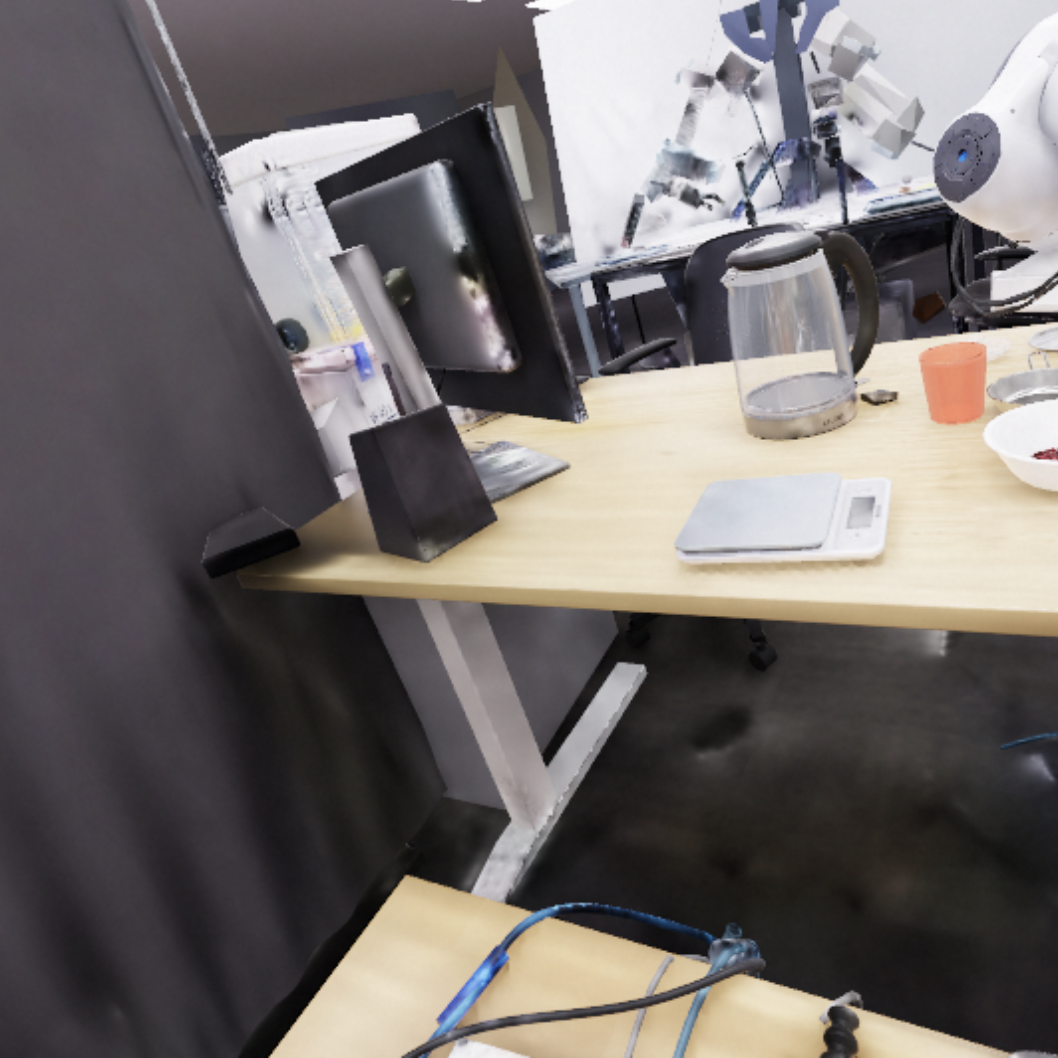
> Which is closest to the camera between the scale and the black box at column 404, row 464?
scale
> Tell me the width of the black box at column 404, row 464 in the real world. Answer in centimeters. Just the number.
13.9
